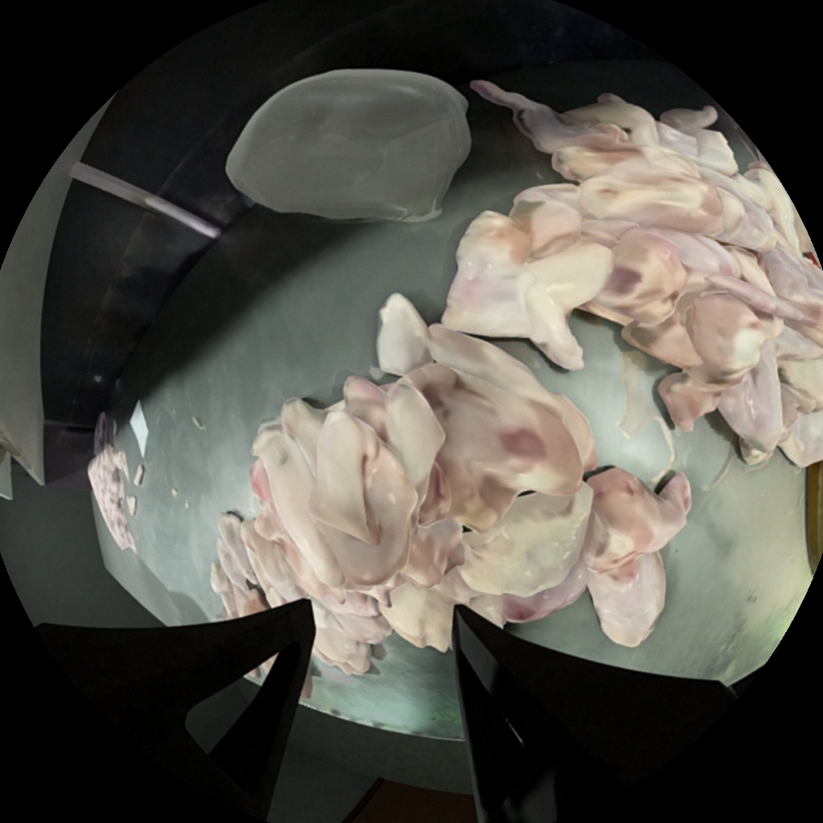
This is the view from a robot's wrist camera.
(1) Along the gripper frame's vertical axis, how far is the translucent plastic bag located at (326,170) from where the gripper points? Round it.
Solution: It's 24 cm up.
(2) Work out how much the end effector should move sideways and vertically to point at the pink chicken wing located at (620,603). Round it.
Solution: Needs 13 cm to the right and 5 cm down to point at the pink chicken wing located at (620,603).
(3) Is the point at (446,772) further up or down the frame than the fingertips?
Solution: In the frame, the point at (446,772) appears further down.
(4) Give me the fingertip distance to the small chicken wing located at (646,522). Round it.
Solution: Looks like 14 cm.
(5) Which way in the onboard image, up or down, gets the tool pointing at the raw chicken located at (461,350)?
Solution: Up in the wrist-cam view.
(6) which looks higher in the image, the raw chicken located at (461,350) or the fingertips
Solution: The raw chicken located at (461,350) is higher in the image.
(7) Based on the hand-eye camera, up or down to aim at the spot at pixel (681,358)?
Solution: Up.
